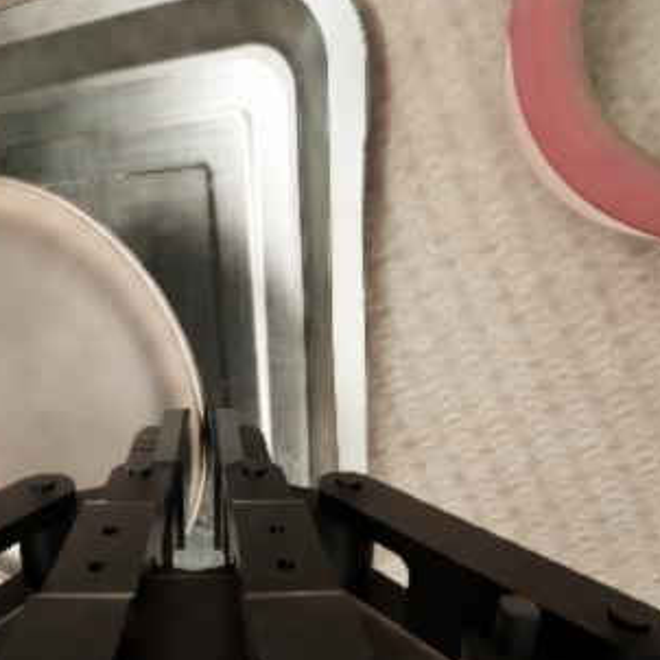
The camera sees the spot at pixel (x=71, y=88) at a depth of 21.2 centimetres.
The camera sees the spot at pixel (x=88, y=53) at a depth of 20.2 centimetres.
The camera sees the spot at pixel (x=110, y=261) at a depth of 15.5 centimetres.
The camera sees the spot at pixel (x=105, y=51) at a depth of 20.1 centimetres.
